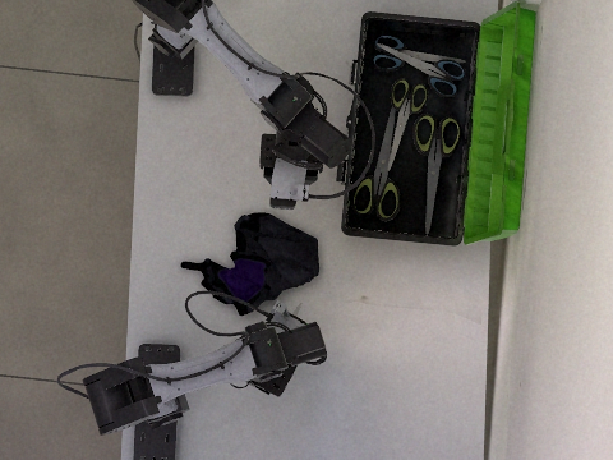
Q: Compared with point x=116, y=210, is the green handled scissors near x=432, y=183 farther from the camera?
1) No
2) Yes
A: 1)
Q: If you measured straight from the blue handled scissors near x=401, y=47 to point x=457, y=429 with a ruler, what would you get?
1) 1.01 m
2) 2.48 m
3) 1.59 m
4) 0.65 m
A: 4)
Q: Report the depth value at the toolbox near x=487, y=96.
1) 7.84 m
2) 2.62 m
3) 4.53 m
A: 3)
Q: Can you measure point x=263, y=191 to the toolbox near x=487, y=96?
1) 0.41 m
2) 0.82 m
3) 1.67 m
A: 1)
